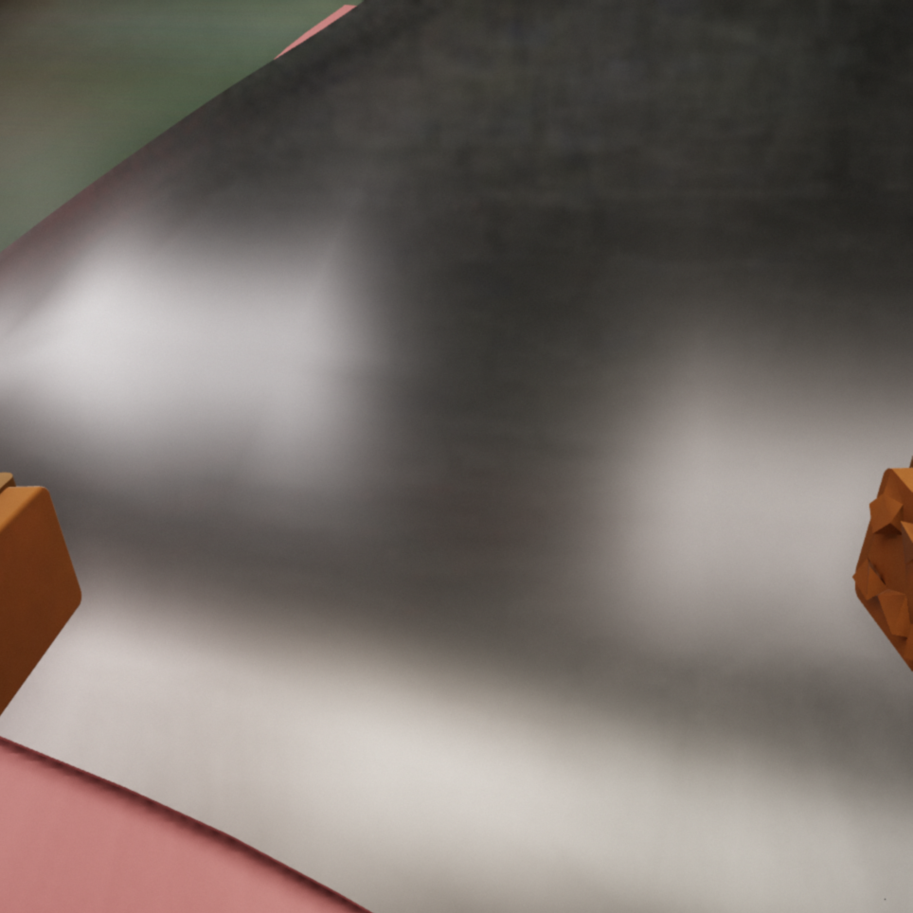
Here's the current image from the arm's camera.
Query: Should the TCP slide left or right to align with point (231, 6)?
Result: Left.
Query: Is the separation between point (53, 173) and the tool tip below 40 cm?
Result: Yes.
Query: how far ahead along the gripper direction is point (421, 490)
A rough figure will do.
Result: Approximately 3 cm.
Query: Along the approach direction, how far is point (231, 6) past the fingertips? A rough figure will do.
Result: Approximately 22 cm.
